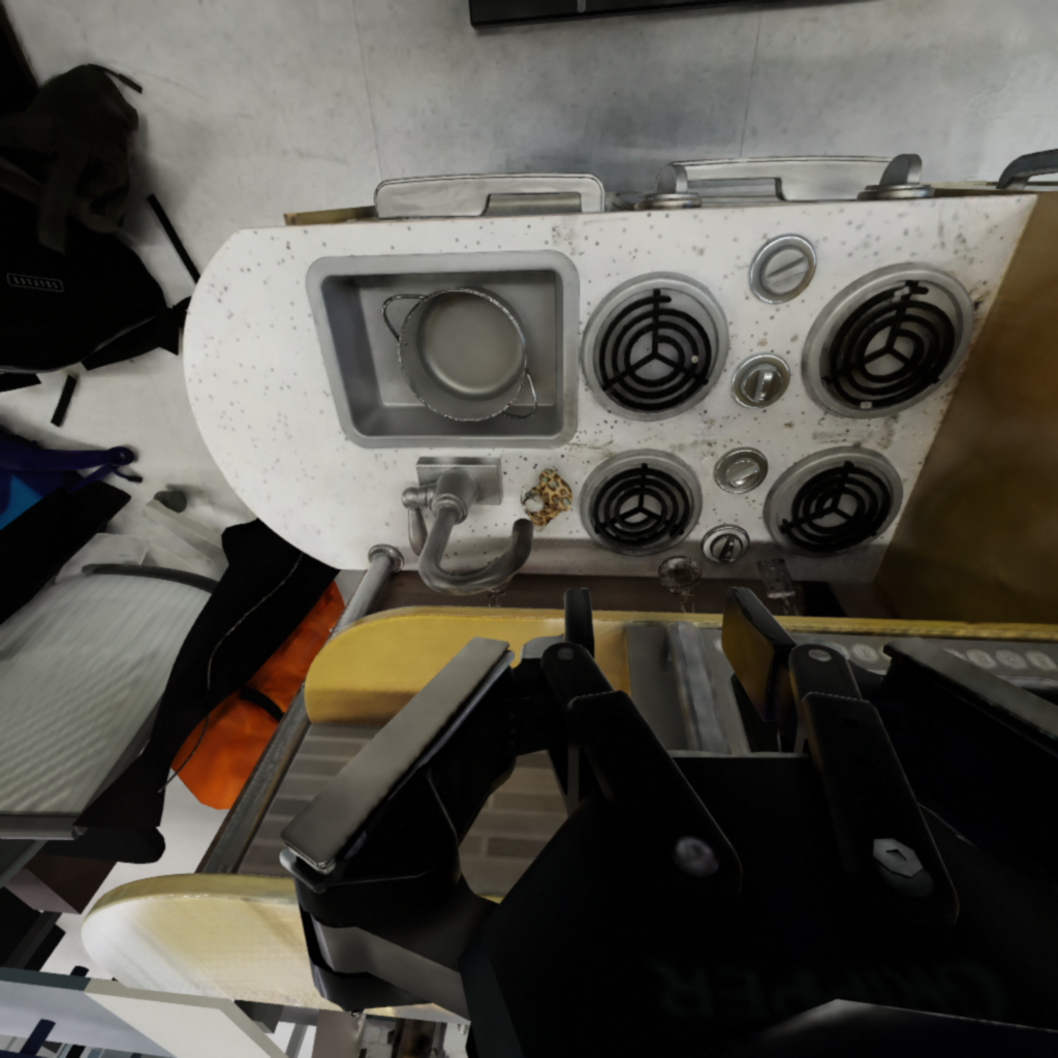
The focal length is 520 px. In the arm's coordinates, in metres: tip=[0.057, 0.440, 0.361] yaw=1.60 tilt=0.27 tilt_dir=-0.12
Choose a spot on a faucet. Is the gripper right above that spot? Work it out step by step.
Faucet: pixel (481, 583)
Where the gripper would land: (609, 333)
Gap right in the image ≈ -0.101 m
Gap up in the image ≈ -0.145 m
Image right, in the arm's axes = (cos(yaw), sin(yaw)) = (cos(1.60), sin(1.60)) = (-0.029, 1.000)
Image up, in the arm's axes = (-sin(yaw), cos(yaw)) = (-1.000, -0.029)
Move = gap right × image right + gap up × image up = -0.101 × (-0.029, 1.000) + (-0.145) × (-1.000, -0.029) = (0.148, -0.097) m
Goal = tip + move = (0.057, 0.440) + (0.148, -0.097) = (0.205, 0.343) m
Length of the move = √(0.148² + (-0.097)²) = 0.177 m
Lined up (within 0.02 m)? 0.177 ≥ 0.02, so no
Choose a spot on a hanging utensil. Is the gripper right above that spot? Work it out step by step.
Hanging utensil: pixel (680, 574)
Where the gripper would land: (609, 333)
Gap right in the image ≈ 0.081 m
Gap up in the image ≈ -0.232 m
Image right, in the arm's axes = (cos(yaw), sin(yaw)) = (cos(1.60), sin(1.60)) = (-0.029, 1.000)
Image up, in the arm's axes = (-sin(yaw), cos(yaw)) = (-1.000, -0.029)
Move = gap right × image right + gap up × image up = 0.081 × (-0.029, 1.000) + (-0.232) × (-1.000, -0.029) = (0.230, 0.088) m
Goal = tip + move = (0.057, 0.440) + (0.230, 0.088) = (0.287, 0.528) m
Length of the move = √(0.230² + 0.088²) = 0.246 m
Lined up (within 0.02 m)? 0.246 ≥ 0.02, so no
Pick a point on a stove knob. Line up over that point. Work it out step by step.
Stove knob: pixel (764, 385)
Where the gripper would land: (609, 333)
Gap right in the image ≈ 0.141 m
Gap up in the image ≈ -0.045 m
Image right, in the arm's axes = (cos(yaw), sin(yaw)) = (cos(1.60), sin(1.60)) = (-0.029, 1.000)
Image up, in the arm's axes = (-sin(yaw), cos(yaw)) = (-1.000, -0.029)
Move = gap right × image right + gap up × image up = 0.141 × (-0.029, 1.000) + (-0.045) × (-1.000, -0.029) = (0.041, 0.142) m
Goal = tip + move = (0.057, 0.440) + (0.041, 0.142) = (0.098, 0.582) m
Length of the move = √(0.041² + 0.142²) = 0.148 m
Lined up before the move (within 0.02 m)? 0.148 ≥ 0.02, so no
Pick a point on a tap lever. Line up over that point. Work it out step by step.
Tap lever: pixel (412, 494)
Where the gripper would land: (609, 333)
Gap right in the image ≈ -0.199 m
Gap up in the image ≈ -0.147 m
Image right, in the arm's axes = (cos(yaw), sin(yaw)) = (cos(1.60), sin(1.60)) = (-0.029, 1.000)
Image up, in the arm's axes = (-sin(yaw), cos(yaw)) = (-1.000, -0.029)
Move = gap right × image right + gap up × image up = -0.199 × (-0.029, 1.000) + (-0.147) × (-1.000, -0.029) = (0.153, -0.195) m
Goal = tip + move = (0.057, 0.440) + (0.153, -0.195) = (0.210, 0.245) m
Length of the move = √(0.153² + (-0.195)²) = 0.248 m
Lined up before the move (within 0.02 m)? 0.248 ≥ 0.02, so no
